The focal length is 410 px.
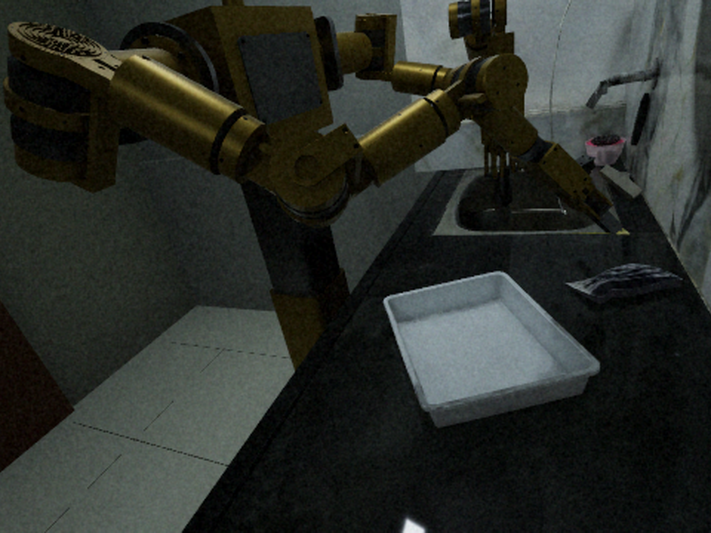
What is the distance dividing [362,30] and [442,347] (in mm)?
891

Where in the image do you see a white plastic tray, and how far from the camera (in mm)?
(473,372), 631 mm

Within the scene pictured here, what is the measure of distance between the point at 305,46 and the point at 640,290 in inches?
32.42

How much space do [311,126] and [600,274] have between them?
2.235 feet

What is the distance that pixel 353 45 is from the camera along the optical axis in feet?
3.453

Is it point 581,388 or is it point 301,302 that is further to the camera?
point 301,302

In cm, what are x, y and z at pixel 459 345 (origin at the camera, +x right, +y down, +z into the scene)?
(17.8, 13.5, 69.1)

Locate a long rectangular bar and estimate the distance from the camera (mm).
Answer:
(619, 184), 1159 mm

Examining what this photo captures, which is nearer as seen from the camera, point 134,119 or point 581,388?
point 134,119

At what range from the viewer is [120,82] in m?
0.424

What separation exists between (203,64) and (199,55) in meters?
0.014

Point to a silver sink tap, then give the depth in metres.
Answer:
(652, 73), 1.006 metres

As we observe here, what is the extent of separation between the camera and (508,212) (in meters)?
0.887

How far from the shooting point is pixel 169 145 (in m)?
0.448

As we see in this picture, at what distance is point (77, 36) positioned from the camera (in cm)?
48.5

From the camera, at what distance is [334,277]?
1.084 meters

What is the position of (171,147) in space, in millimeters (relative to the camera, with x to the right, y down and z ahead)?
(-204, -132, 449)

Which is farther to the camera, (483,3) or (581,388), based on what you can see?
(483,3)

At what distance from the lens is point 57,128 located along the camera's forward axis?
0.468m

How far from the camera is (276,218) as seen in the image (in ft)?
3.100
